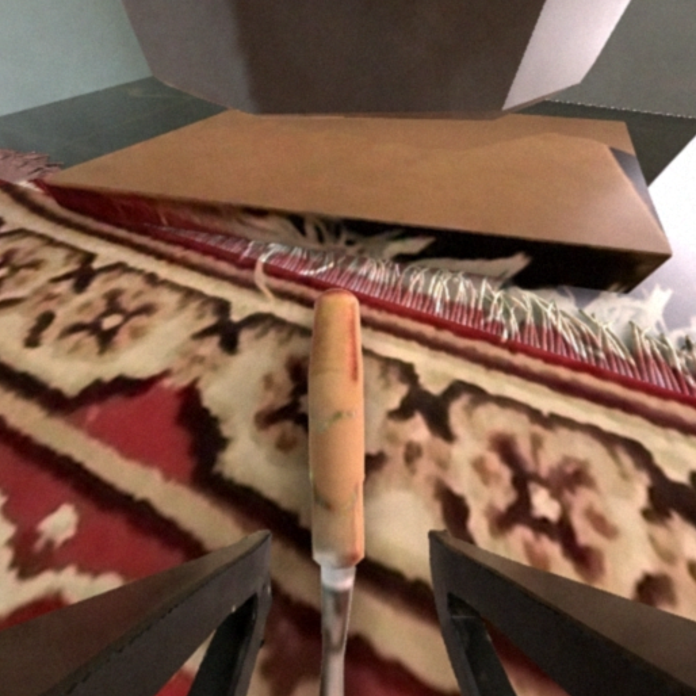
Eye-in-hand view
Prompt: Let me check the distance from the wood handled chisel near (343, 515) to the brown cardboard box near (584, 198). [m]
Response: 0.269m

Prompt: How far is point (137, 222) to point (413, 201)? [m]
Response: 0.228m

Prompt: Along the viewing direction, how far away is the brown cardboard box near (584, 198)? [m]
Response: 0.201m

